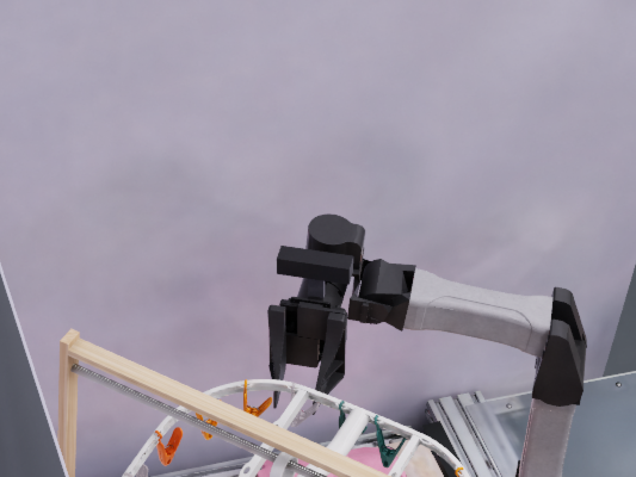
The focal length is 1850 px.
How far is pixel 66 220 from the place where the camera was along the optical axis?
234.9 centimetres

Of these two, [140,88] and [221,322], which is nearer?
[140,88]

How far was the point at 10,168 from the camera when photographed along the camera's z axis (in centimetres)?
226.1

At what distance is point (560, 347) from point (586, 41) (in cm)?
42.6

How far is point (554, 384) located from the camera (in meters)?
2.348

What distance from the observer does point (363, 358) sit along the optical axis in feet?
8.949

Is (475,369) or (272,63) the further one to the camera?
(475,369)

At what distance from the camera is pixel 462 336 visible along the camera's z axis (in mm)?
2769

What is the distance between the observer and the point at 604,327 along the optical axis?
2.868 m

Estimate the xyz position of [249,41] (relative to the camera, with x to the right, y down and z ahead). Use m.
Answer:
(-0.083, -0.240, 2.252)

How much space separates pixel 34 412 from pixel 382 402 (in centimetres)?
126.9

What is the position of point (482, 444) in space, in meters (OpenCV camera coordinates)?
(0.248, 0.311, 2.792)

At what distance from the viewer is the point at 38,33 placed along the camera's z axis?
213.3 cm

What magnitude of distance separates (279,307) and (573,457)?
2.395ft

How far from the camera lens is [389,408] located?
2.829 metres

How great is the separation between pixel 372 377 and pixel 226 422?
80.7cm

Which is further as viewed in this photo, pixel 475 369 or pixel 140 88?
pixel 475 369
